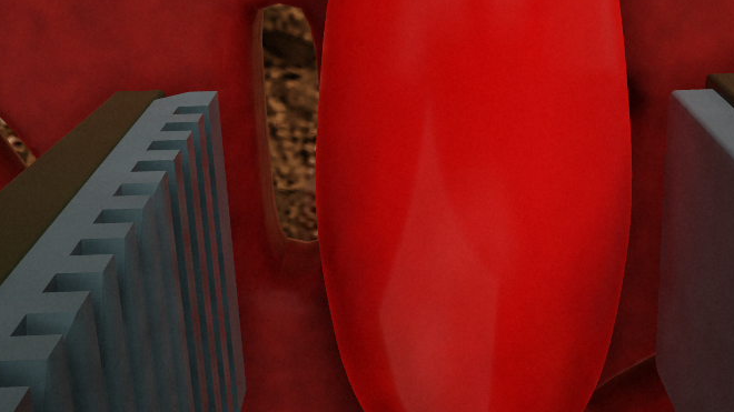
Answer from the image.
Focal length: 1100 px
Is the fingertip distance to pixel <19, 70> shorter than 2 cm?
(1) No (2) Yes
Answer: 1
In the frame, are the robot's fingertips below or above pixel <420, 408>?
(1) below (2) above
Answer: 2
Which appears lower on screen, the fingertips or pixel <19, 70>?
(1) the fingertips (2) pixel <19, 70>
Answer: 1
